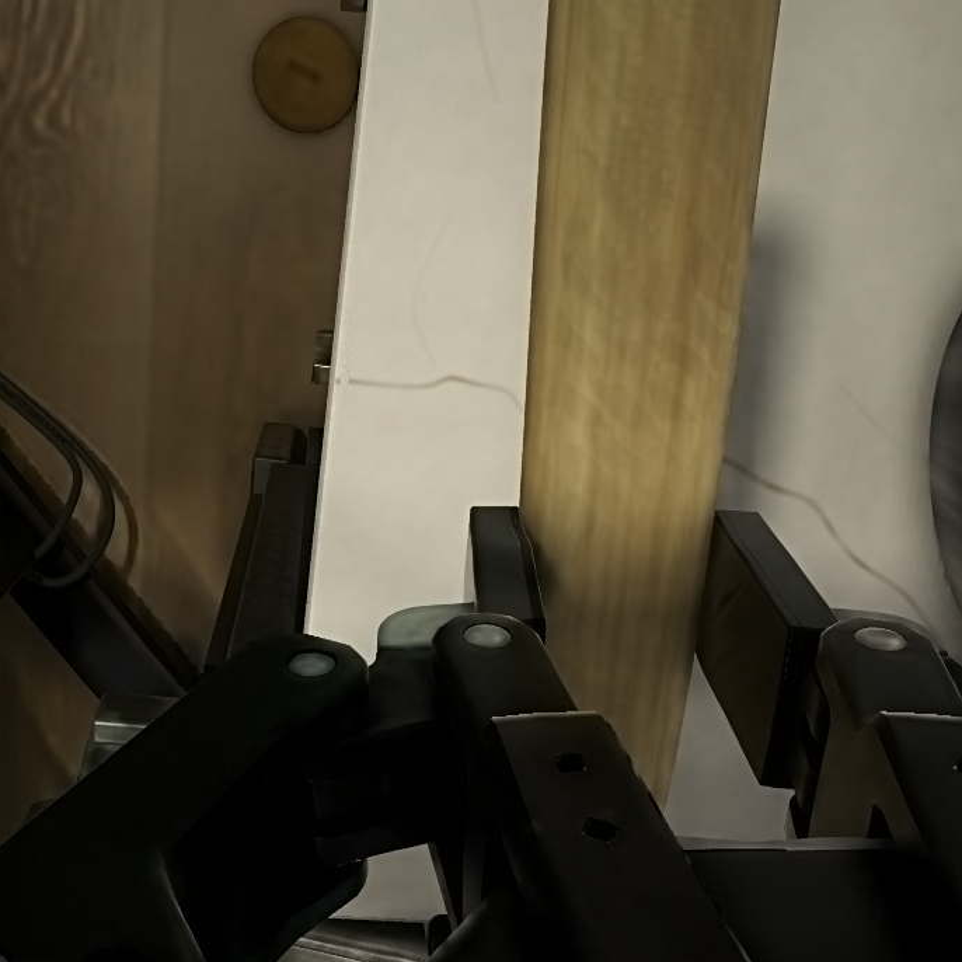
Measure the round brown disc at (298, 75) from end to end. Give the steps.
Real span ≈ 9.7 cm
Opposite edges: (252, 75), (358, 75)
Apparent span = 358 − 252 = 106 px
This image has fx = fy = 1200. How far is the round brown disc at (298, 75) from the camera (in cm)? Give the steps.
Distance = focal length × real span / apparent span = 1200 × 9.7 / 106 = 109.8 cm
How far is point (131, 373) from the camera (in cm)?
118.8
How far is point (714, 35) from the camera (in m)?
0.141
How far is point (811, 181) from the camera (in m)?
0.296
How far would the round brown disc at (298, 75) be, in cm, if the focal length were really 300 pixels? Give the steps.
Distance = focal length × real span / apparent span = 300 × 9.7 / 106 = 27.5 cm
